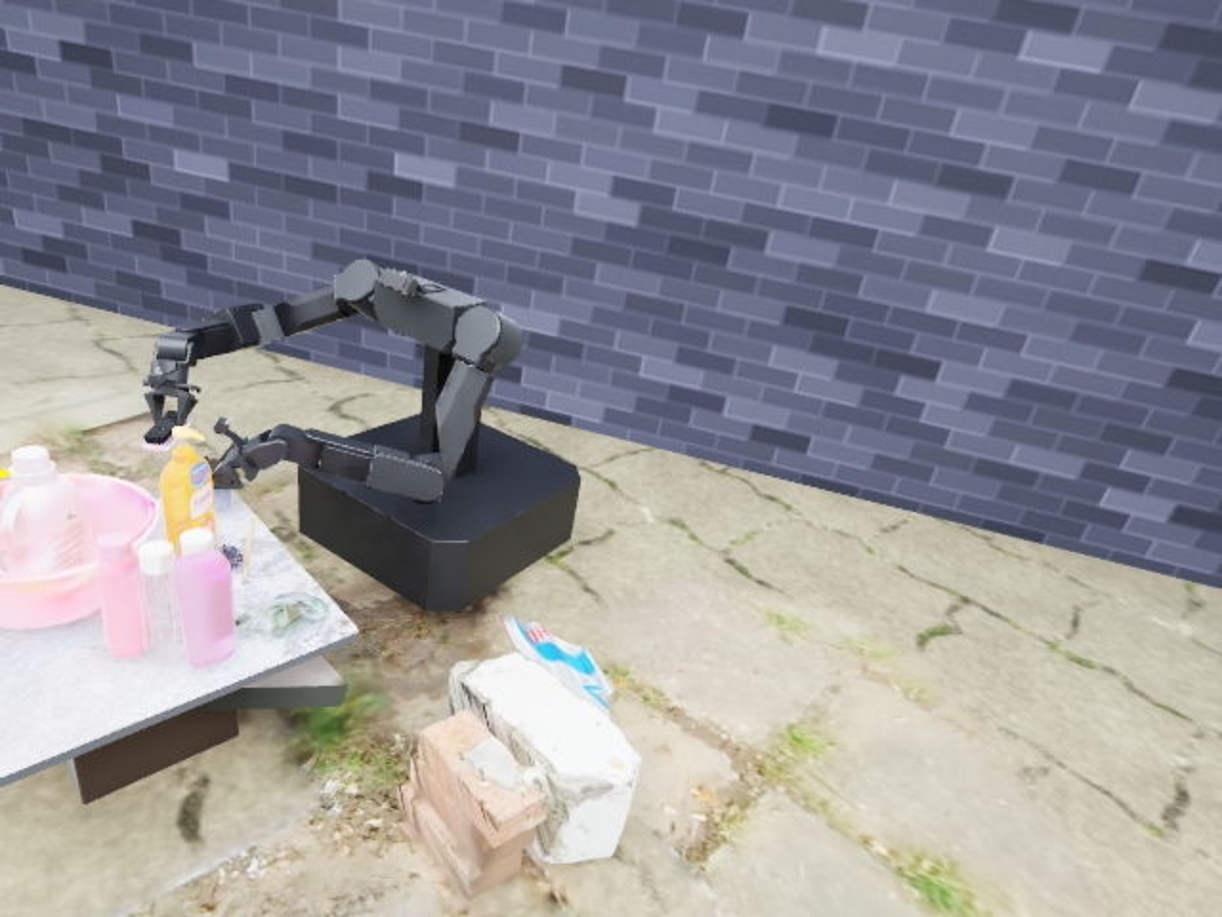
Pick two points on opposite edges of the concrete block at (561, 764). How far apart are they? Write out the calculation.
True span: about 41.4 cm
Edges: (492, 659), (616, 847)
Span in the image = sqrt((616 - 492)^2 + (847 - 659)^2) = 225 px
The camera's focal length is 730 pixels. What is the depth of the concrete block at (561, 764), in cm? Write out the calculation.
Distance = focal length * true span / span in the image = 730 * 41.4 / 225 = 134.3 cm
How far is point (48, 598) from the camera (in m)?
1.187
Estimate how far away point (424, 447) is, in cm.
202.5
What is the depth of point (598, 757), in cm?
129.5
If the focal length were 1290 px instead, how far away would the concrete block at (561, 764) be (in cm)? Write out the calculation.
Distance = focal length * true span / span in the image = 1290 * 41.4 / 225 = 237.4 cm
